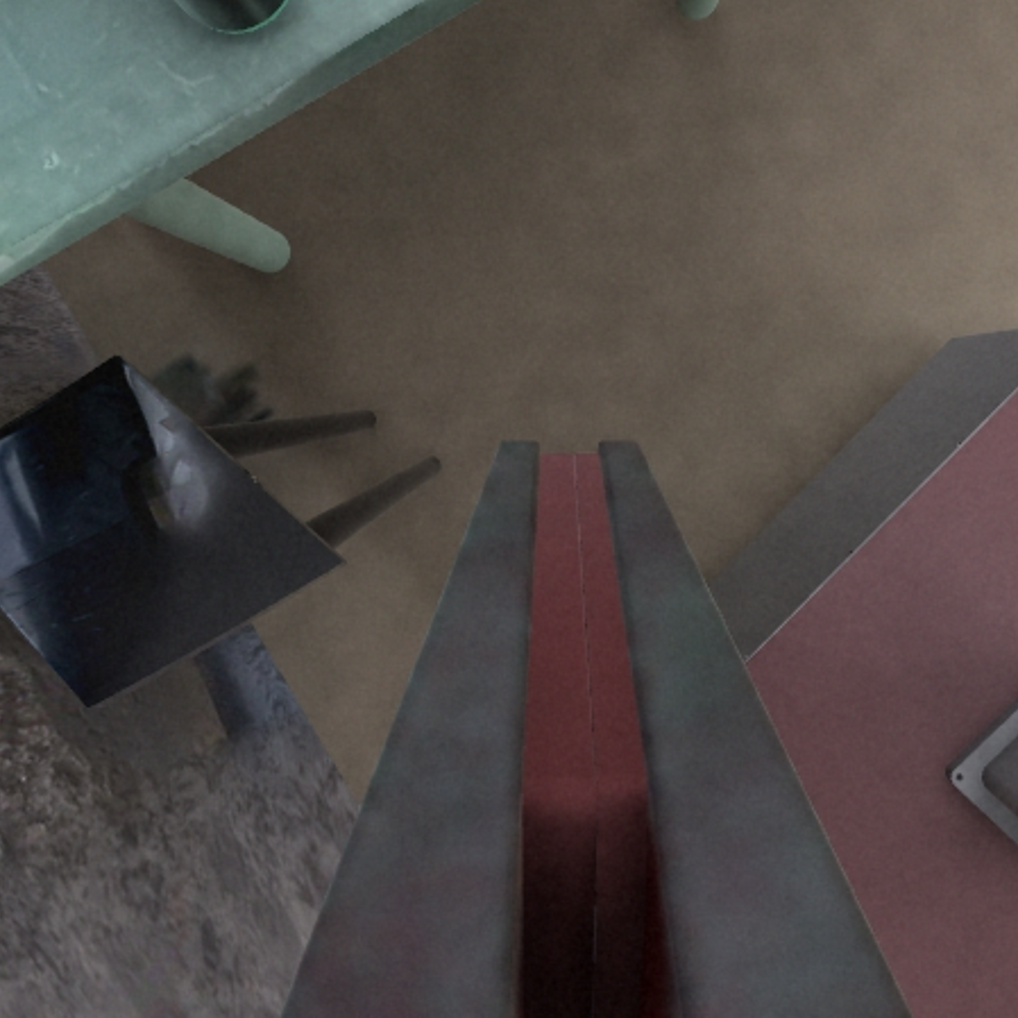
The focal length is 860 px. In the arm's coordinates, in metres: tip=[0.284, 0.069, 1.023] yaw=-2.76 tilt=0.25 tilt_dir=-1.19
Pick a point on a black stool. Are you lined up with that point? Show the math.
Black stool: at (116, 529)
Going straight down, the gripper lands at: (555, 403)
Offset right in the picture ≈ -0.218 m
Offset up in the picture ≈ -0.054 m
Picture right, in the arm's axes = (cos(yaw), sin(yaw)) = (cos(-2.76), sin(-2.76)) = (-0.928, -0.372)
Picture up, in the arm's axes = (-sin(yaw), cos(yaw)) = (0.372, -0.928)
Move = offset right × picture right + offset up × picture up = -0.218 × (-0.928, -0.372) + (-0.054) × (0.372, -0.928) = (0.182, 0.131) m
Goal = tip + move = (0.284, 0.069) + (0.182, 0.131) = (0.466, 0.200) m
Length of the move = √(0.182² + 0.131²) = 0.224 m
Lined up (within 0.02 m)? 0.224 ≥ 0.02, so no
